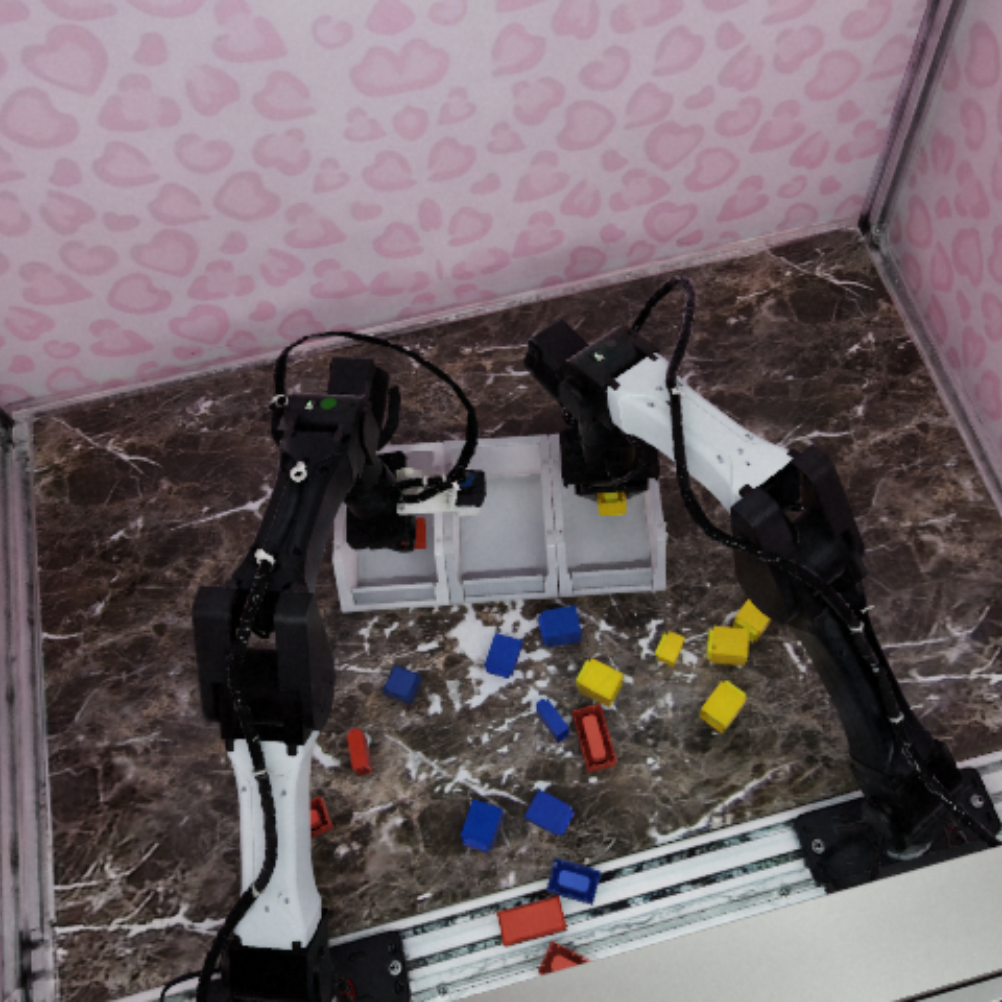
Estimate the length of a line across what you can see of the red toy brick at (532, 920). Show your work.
Physical size: about 6.2 cm
Edges: (501, 929), (563, 913)
Size in the image = sqrt((563 - 501)^2 + (929 - 913)^2) = 64 px
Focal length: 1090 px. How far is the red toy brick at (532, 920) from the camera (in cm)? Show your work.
Depth = focal length * physical size / size in the image = 1090 * 6.2 / 64 = 105.6 cm
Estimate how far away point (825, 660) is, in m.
0.949
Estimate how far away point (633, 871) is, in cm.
112.0
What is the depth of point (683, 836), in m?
1.126
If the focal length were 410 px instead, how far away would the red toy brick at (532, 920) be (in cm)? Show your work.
Depth = focal length * physical size / size in the image = 410 * 6.2 / 64 = 39.7 cm
